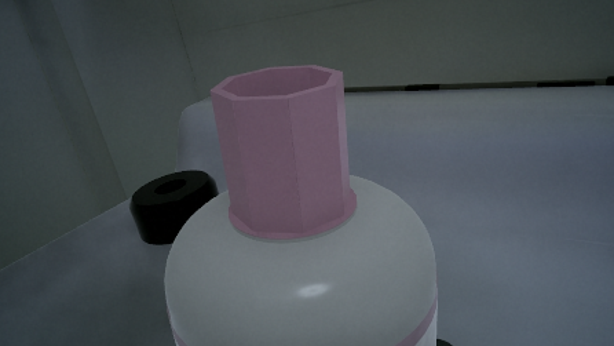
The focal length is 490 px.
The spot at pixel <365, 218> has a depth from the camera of 7 cm.
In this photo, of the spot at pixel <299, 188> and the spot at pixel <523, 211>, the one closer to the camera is the spot at pixel <299, 188>.
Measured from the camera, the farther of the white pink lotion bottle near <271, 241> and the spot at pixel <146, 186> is the spot at pixel <146, 186>.
